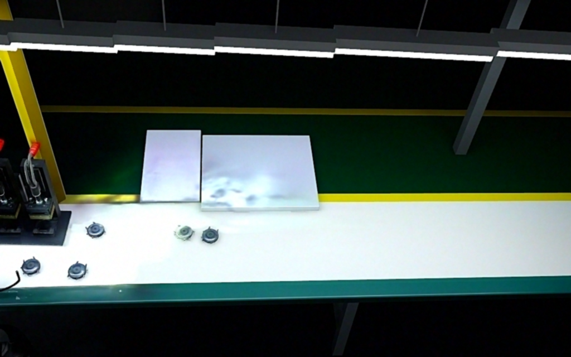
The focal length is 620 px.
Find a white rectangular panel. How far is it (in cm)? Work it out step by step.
Pixel: (243, 170)
Edge pixels: (201, 173), (315, 173)
Apparent span = 315 - 201 = 114 px
Physical span: about 38.0 cm
Depth = focal length * physical span / apparent span = 620 * 38.0 / 114 = 206.7 cm
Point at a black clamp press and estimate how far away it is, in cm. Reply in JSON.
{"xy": [18, 223], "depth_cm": 186.1}
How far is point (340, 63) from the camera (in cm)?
254.9
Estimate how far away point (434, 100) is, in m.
2.436
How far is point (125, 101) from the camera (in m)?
2.290
